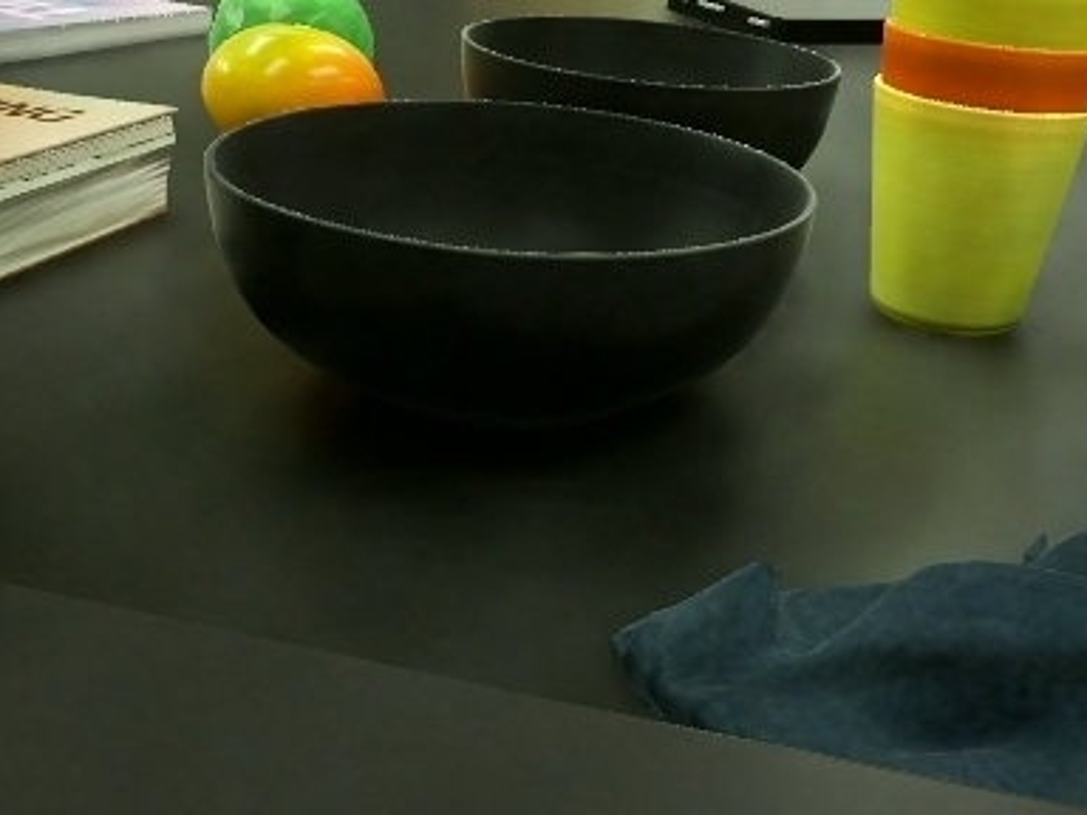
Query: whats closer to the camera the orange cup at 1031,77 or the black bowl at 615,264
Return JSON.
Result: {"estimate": "black bowl"}
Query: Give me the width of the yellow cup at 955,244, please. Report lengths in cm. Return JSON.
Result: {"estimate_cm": 6.5}
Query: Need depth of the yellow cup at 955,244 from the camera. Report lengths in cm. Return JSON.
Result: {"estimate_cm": 46.7}
